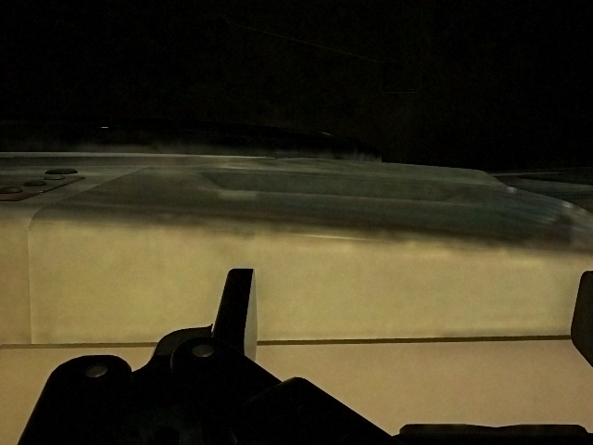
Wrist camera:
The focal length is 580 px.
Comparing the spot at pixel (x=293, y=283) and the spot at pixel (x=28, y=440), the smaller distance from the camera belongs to the spot at pixel (x=28, y=440).
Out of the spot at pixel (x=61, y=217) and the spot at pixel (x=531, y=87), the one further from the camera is the spot at pixel (x=531, y=87).
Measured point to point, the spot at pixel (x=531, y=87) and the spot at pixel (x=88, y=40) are 35 in apart.
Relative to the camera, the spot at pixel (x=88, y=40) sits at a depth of 46 in.
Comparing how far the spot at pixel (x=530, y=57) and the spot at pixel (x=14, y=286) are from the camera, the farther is the spot at pixel (x=530, y=57).
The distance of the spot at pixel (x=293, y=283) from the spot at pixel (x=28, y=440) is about 4 in.
